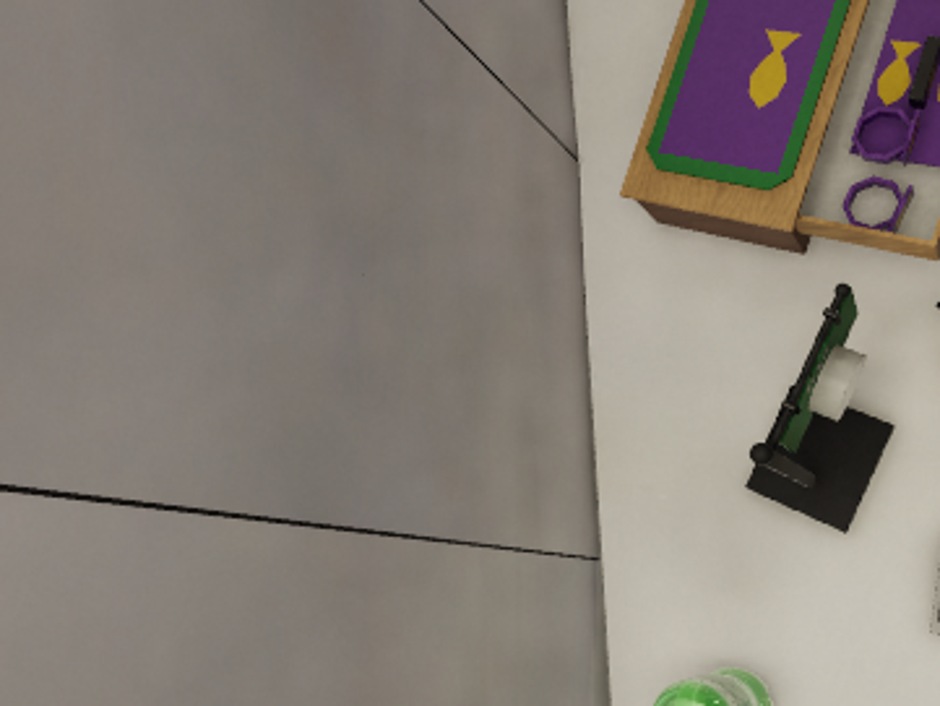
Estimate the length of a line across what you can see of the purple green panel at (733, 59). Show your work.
Real span ~ 13.2 cm
Edges: (682, 42), (822, 89)
Span in pixels = sqrt((822 - 682)**2 + (89 - 42)**2) = 148 px
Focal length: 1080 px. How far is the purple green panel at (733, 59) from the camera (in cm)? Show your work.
Distance from the camera = focal length * real span / span in pixels = 1080 * 13.2 / 148 = 96.3 cm
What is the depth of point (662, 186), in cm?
95.5
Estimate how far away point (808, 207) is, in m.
0.939
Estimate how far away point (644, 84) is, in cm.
109.2
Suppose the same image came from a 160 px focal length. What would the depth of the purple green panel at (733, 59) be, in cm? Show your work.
Distance from the camera = focal length * real span / span in pixels = 160 * 13.2 / 148 = 14.3 cm
